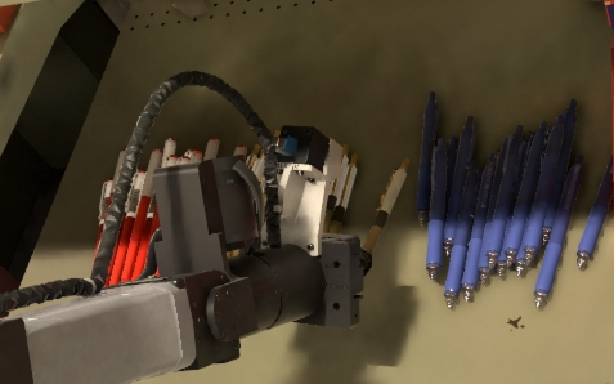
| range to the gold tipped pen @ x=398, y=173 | 1.13 m |
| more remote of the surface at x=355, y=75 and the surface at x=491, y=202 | The surface at x=355, y=75 |
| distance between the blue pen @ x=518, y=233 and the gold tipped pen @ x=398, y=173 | 0.13 m |
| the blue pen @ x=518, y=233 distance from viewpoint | 1.05 m |
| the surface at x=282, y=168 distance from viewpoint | 1.00 m |
